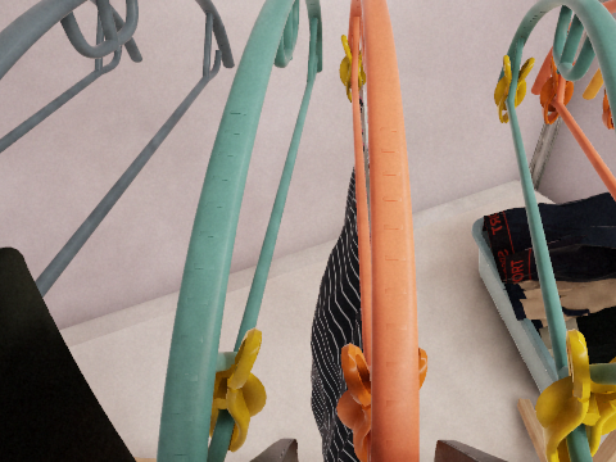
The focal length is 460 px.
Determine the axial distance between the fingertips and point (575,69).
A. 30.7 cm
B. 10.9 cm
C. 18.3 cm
B.
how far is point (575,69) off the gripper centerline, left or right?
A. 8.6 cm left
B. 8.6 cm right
B.
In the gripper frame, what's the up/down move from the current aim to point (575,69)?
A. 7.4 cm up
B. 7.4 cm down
A.
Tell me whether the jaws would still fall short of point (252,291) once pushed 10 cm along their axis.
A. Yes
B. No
B.
